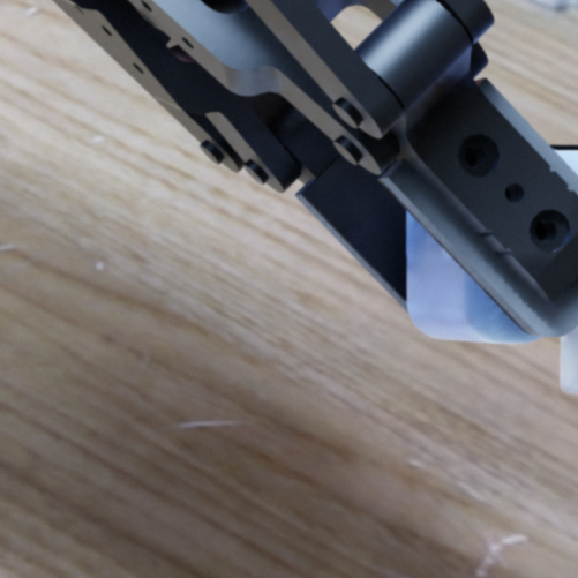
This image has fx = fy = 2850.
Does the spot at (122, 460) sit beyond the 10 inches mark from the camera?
yep
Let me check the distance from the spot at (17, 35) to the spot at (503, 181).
12.9 inches
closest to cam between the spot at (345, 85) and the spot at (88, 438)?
the spot at (345, 85)
